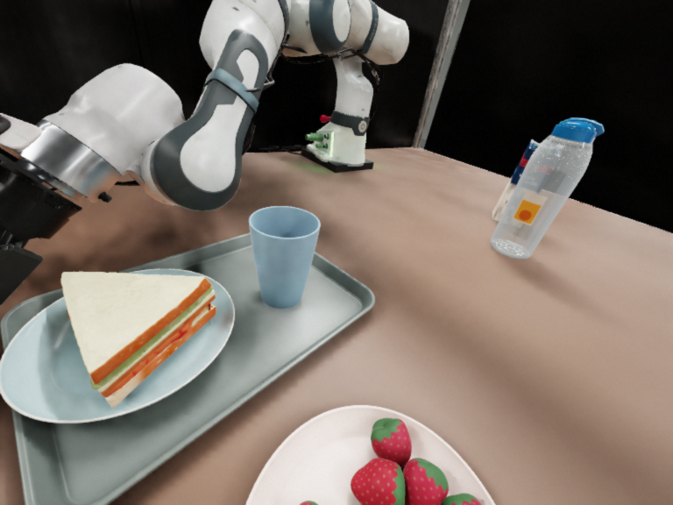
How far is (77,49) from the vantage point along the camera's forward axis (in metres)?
0.60

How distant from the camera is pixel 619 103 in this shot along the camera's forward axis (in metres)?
0.92

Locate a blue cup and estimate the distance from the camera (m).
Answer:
(290, 247), 0.297 m

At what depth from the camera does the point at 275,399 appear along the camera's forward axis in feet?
0.87

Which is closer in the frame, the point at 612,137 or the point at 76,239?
the point at 76,239

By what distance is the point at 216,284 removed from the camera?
342mm

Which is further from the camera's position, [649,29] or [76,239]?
[649,29]

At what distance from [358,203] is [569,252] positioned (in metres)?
0.50

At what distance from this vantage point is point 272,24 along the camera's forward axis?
1.408 feet

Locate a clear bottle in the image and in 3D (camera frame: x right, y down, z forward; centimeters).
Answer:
(559,181), at (38.3, -12.3, 47.8)

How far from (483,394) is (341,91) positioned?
2.744 ft

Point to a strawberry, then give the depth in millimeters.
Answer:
[379, 478], 195 millimeters

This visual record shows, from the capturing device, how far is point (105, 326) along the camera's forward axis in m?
0.23

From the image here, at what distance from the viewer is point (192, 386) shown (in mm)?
262

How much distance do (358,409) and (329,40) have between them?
583 mm

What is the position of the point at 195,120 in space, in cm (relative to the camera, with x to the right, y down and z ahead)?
(-16.3, -15.3, 32.3)

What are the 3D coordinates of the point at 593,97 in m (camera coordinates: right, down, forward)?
(0.886, -0.533, 0.959)

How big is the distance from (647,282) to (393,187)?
0.60 meters

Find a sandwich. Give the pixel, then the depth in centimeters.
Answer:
(132,322), 23.3 centimeters

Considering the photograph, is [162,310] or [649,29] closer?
[162,310]

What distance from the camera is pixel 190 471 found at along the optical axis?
0.21 m
